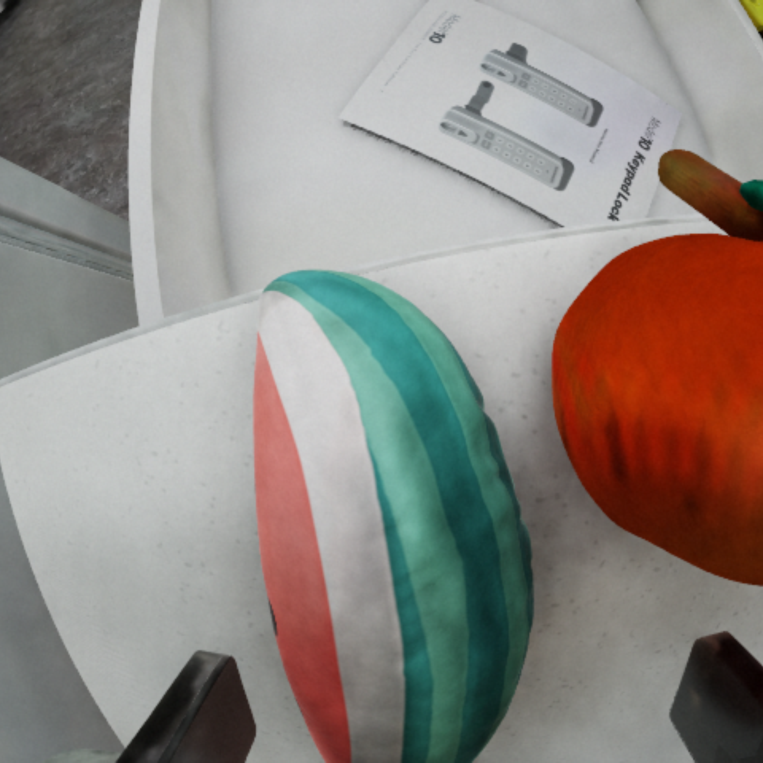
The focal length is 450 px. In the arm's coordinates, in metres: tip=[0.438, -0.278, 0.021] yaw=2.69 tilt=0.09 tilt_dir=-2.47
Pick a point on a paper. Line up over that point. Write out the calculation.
Paper: at (595, 142)
Spot straight below the gripper: (448, 588)
Gap right in the image ≈ 0.118 m
Gap up in the image ≈ 0.214 m
Image right, in the arm's axes = (cos(yaw), sin(yaw)) = (cos(2.69), sin(2.69)) = (-0.900, 0.436)
Image up, in the arm's axes = (-sin(yaw), cos(yaw)) = (-0.436, -0.900)
Move = gap right × image right + gap up × image up = 0.118 × (-0.900, 0.436) + 0.214 × (-0.436, -0.900) = (-0.200, -0.141) m
Goal = tip + move = (0.438, -0.278) + (-0.200, -0.141) = (0.238, -0.419) m
Length of the move = √((-0.200)² + (-0.141)²) = 0.245 m
Lined up before the move (within 0.02 m)? 0.245 ≥ 0.02, so no
